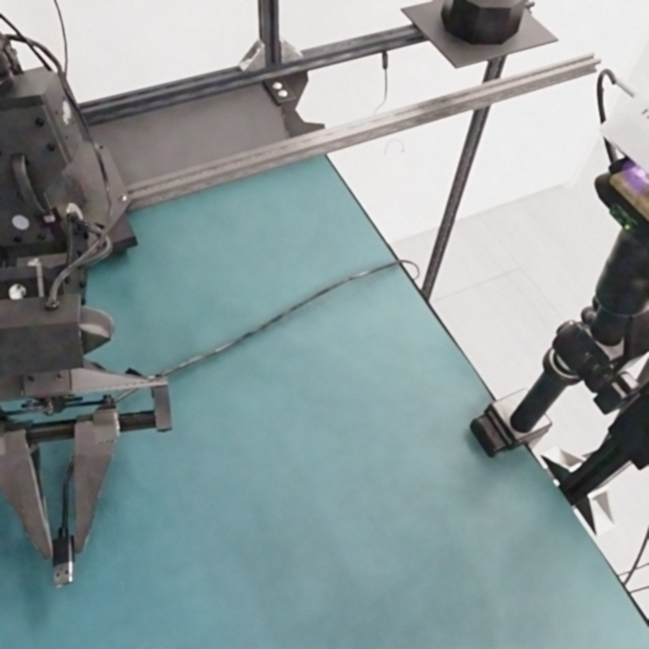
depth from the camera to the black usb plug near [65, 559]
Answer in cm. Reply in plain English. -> Looks like 42.5 centimeters.
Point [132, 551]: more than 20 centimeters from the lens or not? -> Yes
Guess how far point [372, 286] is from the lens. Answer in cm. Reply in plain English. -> The depth is 61.8 centimeters.
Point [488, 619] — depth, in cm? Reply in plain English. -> Close to 45.7 centimeters.
